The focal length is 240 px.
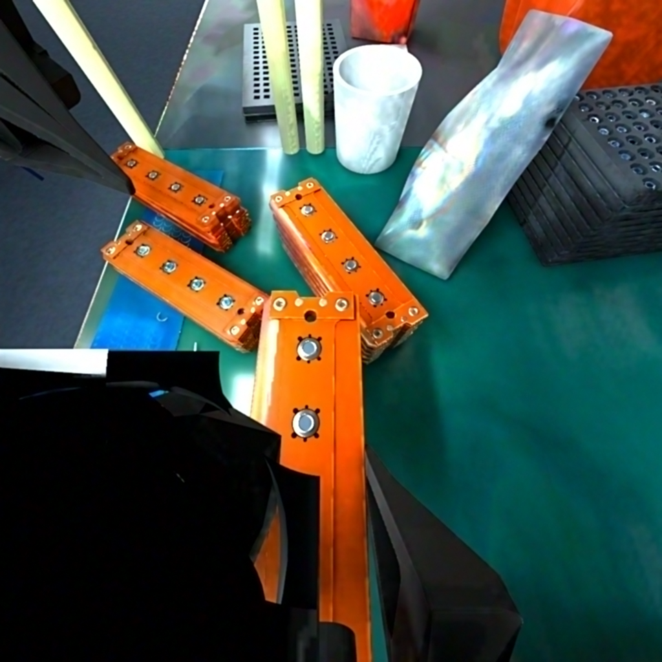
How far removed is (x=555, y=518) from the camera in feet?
0.704

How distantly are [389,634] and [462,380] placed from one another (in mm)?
223

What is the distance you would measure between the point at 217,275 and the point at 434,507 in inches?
12.27

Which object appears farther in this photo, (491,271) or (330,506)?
(491,271)

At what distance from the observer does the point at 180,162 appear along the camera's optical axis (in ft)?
1.244

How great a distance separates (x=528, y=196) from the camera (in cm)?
31.8

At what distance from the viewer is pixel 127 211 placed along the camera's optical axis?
34.3 cm

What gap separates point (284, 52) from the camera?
0.281 m

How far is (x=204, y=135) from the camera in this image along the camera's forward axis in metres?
0.403

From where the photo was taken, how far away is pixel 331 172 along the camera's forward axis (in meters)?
0.371

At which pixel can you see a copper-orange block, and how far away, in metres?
(218, 205), 0.283 metres

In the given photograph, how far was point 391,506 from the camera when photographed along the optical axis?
0.252 feet

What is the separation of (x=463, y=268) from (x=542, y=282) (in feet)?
0.325

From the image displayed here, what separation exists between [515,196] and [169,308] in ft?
1.601

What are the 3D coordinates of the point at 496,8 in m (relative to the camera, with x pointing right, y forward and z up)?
(0.394, 0.565, 0.770)

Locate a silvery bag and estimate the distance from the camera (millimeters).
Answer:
[534, 97], 244 millimeters

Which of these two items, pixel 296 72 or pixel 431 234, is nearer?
pixel 431 234

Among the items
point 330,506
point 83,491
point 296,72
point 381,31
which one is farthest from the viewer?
point 381,31

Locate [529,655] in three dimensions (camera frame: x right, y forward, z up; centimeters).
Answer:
(15.4, 18.4, -25.2)

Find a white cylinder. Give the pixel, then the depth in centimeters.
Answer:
(368,139), 32.1 centimeters
